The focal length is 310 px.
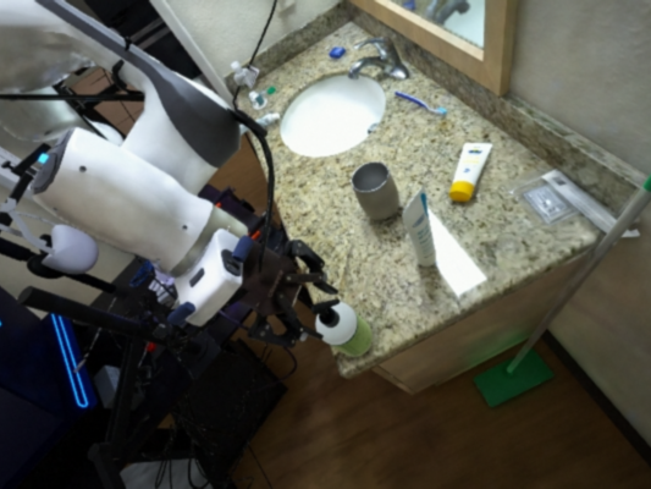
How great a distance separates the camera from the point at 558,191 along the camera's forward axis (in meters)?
0.553

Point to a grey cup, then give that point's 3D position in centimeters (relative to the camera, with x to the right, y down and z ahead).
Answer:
(374, 177), at (10.8, -14.6, 67.1)

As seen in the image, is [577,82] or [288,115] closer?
[577,82]

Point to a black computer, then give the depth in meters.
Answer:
[11,390], 0.627 meters

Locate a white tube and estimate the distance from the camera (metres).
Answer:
(470, 176), 0.619 metres

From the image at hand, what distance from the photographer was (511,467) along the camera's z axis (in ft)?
3.296

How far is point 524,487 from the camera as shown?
970mm

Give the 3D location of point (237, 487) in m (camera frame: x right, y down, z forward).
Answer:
(-0.367, 1.019, 1.315)

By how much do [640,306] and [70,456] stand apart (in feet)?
4.341

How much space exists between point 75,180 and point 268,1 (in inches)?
45.92

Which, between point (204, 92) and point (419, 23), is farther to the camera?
point (419, 23)

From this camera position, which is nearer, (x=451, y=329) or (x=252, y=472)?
(x=451, y=329)

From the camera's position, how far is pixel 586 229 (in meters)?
0.509

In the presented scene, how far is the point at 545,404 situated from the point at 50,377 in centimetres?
148.8

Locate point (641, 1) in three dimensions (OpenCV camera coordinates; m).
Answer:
(0.364, -0.279, 0.340)

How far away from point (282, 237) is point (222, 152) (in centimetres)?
56.7

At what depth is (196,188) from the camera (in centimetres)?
37.6

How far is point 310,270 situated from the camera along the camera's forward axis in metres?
0.452

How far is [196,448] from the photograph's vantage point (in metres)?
1.336

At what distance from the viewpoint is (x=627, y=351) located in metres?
0.708
